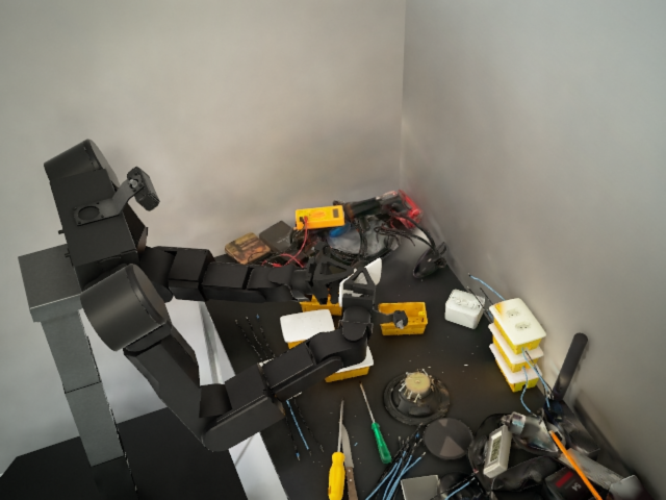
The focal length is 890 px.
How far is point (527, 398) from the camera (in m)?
1.971
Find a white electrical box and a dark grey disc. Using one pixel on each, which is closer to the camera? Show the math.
White electrical box: pixel (457, 302), depth ≈ 211.9 cm
Dark grey disc: pixel (443, 447), depth ≈ 187.3 cm
Comparison: 187.3 < 211.9
Closer to the camera: dark grey disc
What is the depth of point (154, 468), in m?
2.417
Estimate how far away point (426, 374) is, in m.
1.952
